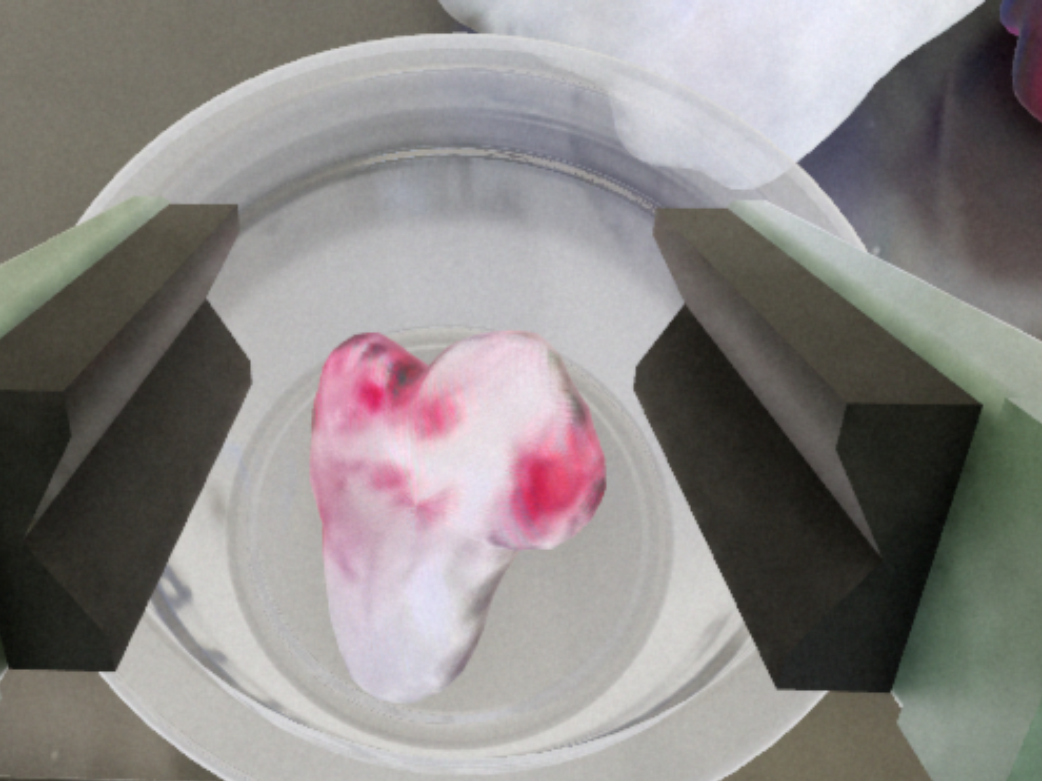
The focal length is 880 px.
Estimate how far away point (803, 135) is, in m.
0.137
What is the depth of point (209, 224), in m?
0.087
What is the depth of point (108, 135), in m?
0.182
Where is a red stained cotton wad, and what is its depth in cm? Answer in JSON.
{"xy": [514, 470], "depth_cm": 13.0}
